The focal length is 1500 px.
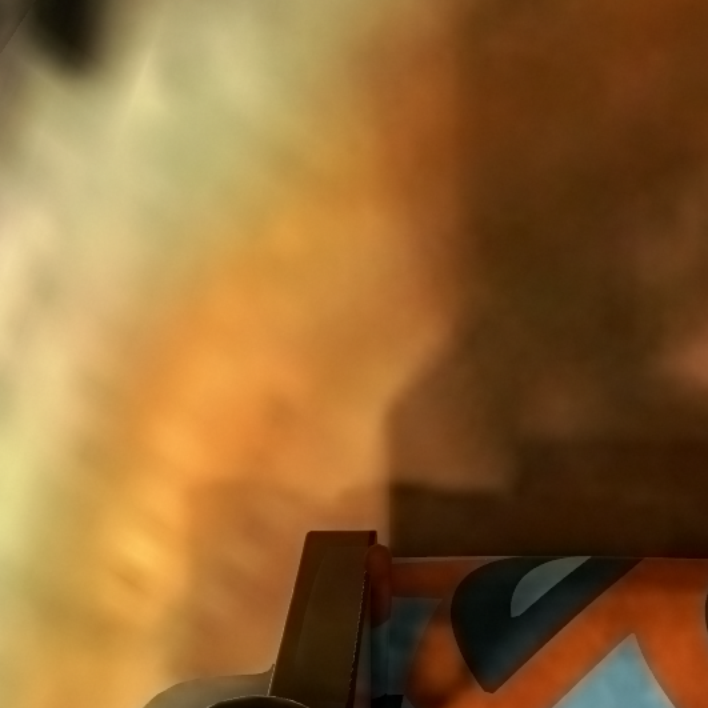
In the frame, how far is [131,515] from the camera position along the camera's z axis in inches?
6.92

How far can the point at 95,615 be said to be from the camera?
0.593ft

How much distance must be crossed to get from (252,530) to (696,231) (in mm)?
61

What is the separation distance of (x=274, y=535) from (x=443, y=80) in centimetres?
5.5

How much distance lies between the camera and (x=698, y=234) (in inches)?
6.03

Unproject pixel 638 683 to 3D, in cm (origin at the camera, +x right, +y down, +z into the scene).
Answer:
(2.8, 3.2, 14.5)

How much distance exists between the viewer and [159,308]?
0.17 metres

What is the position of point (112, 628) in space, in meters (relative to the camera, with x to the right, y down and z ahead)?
(-0.029, 0.033, 0.181)

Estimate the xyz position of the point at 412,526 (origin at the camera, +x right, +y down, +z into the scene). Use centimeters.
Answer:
(0.7, 1.9, 16.9)

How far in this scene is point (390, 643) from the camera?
14.6 cm

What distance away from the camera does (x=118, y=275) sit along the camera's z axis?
0.17 metres

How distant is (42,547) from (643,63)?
89 mm

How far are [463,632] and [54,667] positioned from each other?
62 millimetres

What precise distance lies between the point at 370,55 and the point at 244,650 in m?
0.07

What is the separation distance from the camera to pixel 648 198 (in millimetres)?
153

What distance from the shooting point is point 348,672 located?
0.421ft

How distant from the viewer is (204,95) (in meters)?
0.16
